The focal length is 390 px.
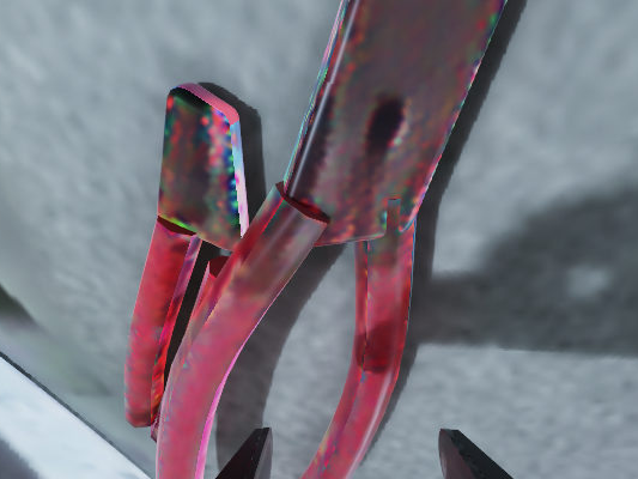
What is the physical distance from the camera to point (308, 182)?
2.66 inches

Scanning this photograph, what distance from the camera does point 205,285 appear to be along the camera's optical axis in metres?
0.09

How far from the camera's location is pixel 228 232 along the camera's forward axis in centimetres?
8.4

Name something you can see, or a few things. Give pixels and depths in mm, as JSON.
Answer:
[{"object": "red handled pliers", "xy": [390, 134], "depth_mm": 65}, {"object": "small red handled cutters", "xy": [212, 173], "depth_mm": 78}]

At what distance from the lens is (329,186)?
0.224 ft

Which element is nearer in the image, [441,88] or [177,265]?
[441,88]

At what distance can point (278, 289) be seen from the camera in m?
0.08

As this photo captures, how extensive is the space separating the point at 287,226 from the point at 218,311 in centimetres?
2.4

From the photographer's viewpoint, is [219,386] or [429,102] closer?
[429,102]

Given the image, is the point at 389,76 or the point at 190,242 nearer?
the point at 389,76

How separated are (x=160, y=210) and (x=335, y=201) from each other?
0.04 metres

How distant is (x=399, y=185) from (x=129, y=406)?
0.10 meters

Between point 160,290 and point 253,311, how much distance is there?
0.03 metres

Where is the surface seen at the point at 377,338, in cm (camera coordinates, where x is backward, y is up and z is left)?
(-8.8, -2.2, -1.3)

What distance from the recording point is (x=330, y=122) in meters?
0.06

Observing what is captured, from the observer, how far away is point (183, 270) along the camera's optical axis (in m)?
0.09

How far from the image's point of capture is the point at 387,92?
6.1 cm

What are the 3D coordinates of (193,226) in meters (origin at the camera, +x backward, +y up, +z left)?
(-0.085, 0.003, 0.027)
